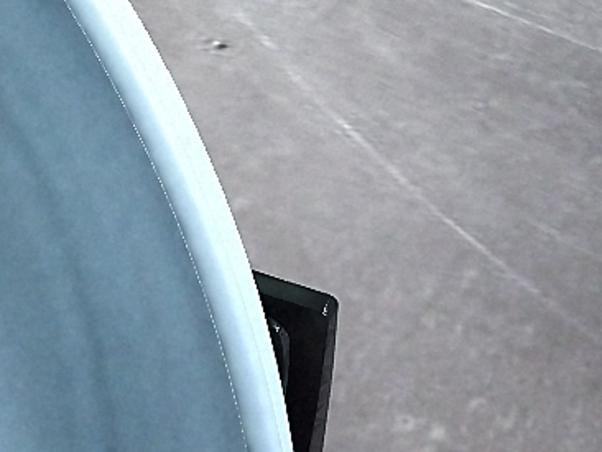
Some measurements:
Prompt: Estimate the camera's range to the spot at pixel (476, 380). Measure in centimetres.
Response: 42.8 centimetres

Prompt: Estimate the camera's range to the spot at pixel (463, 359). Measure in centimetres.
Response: 43.4 centimetres

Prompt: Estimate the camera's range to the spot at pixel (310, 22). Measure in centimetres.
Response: 57.1 centimetres

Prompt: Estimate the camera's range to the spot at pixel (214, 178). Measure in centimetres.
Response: 11.9 centimetres

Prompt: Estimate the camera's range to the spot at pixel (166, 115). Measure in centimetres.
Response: 11.0 centimetres

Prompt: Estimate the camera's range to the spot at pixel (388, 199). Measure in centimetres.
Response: 48.9 centimetres

